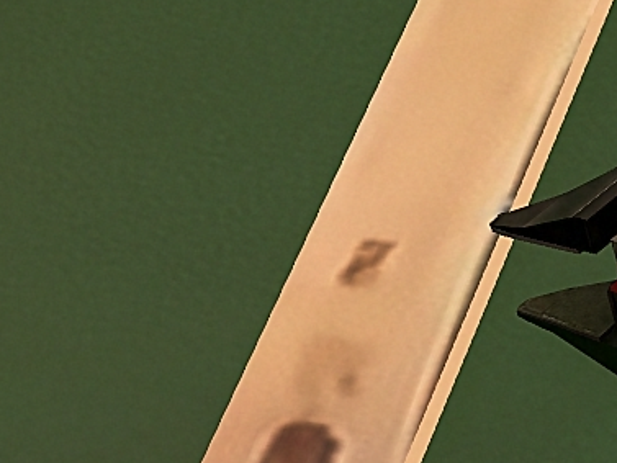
> What's the camera's distance to the plain wooden bat near (419, 242)? Tell me briefly.
About 2.25 m from the camera.
> Depth to the point at (565, 206), please. Answer in a sentence.
It's roughly 2.15 m from the lens.
> How far does the point at (251, 391) lie from the point of view of this shot? Tell me briefly.
Somewhere near 2.18 m.
> What is the distance between the camera and the point at (455, 139)? Answer in a sentence.
That's 2.31 m.
> distance from camera to the point at (473, 120)? Answer in a sentence.
The point at (473, 120) sits about 2.32 m away.
> how far the point at (251, 391) from the plain wooden bat near (419, 242)
Tell me briefly.
0.14 m
> Work out how far the point at (262, 436) is from the camera's viewpoint. Tell me briefly.
About 2.15 m.
> How far is the point at (473, 120) located from the point at (573, 328)? Tell me briefly.
About 0.19 m, straight-line.
